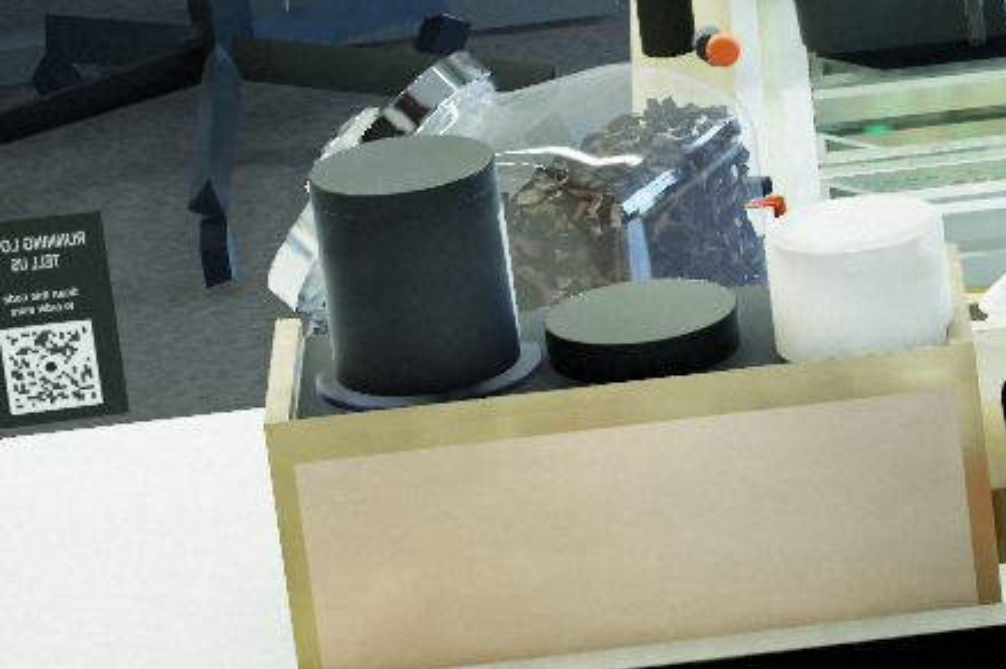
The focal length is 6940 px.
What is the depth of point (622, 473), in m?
2.508
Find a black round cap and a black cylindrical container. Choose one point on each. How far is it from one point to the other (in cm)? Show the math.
Black round cap: at (695, 335), depth ~ 251.5 cm
Black cylindrical container: at (402, 285), depth ~ 250.1 cm
Difference in the image plane ~ 10.7 cm
Depth difference = 251.5 - 250.1 = 1.4 cm
Distance = sqrt(difference in the image plane**2 + depth difference**2) = sqrt(10.7**2 + 1.4**2) = 10.8 cm
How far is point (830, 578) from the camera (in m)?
2.524
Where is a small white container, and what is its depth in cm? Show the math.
Location: (830, 260)
Edges: (770, 286), (946, 265)
Apparent span = sqrt((946 - 770)**2 + (286 - 265)**2) = 177 px
True span ~ 6.4 cm
Distance = focal length * true span / apparent span = 6940 * 6.4 / 177 = 250.9 cm
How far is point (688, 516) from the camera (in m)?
2.514
